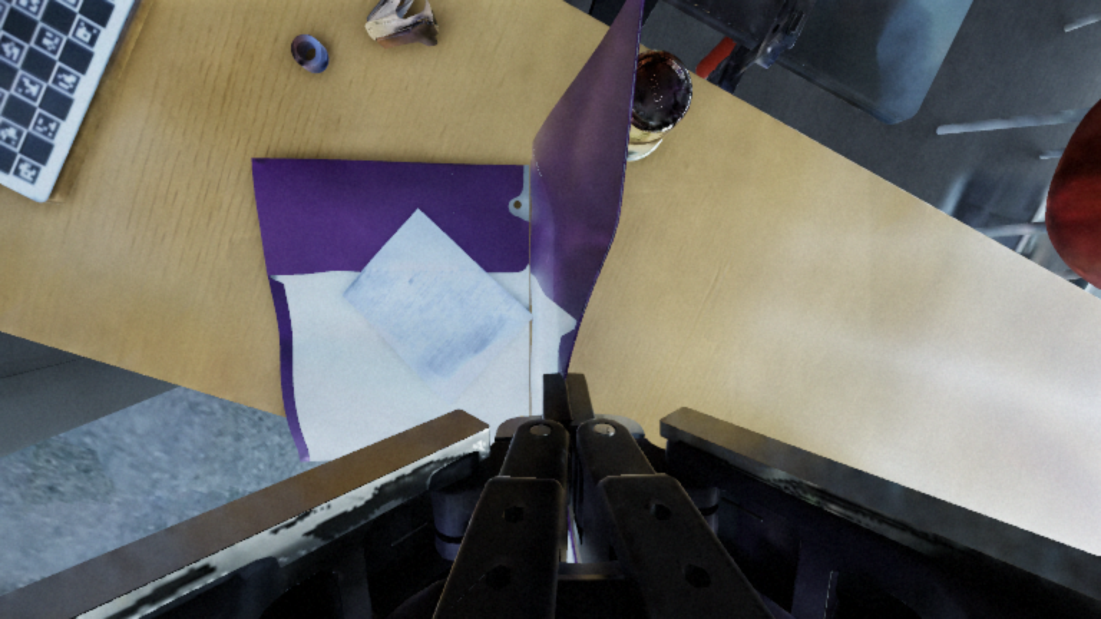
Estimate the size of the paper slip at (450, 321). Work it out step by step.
Real size ≈ 14.6 cm
Opposite edges: (377, 252), (491, 360)
Size in the image = √((491 − 377)² + (360 − 252)²) = 157 px
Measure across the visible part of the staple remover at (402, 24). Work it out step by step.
Real size ≈ 6.0 cm
Opposite edges: (365, 24), (437, 24)
Size in the image = 437 − 365 = 72 px
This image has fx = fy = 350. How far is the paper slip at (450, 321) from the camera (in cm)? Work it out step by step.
Distance from the camera = focal length × real size ÷ size in the image = 350 × 14.6 ÷ 157 = 32.5 cm
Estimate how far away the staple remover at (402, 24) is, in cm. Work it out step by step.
Distance from the camera = focal length × real size ÷ size in the image = 350 × 6.0 ÷ 72 = 29.2 cm
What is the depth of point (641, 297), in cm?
36.2
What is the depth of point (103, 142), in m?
0.291
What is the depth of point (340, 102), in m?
0.304
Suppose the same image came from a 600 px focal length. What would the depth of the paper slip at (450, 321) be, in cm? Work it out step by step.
Distance from the camera = focal length × real size ÷ size in the image = 600 × 14.6 ÷ 157 = 55.8 cm
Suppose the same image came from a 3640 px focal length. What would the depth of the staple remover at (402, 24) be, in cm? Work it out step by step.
Distance from the camera = focal length × real size ÷ size in the image = 3640 × 6.0 ÷ 72 = 303.3 cm
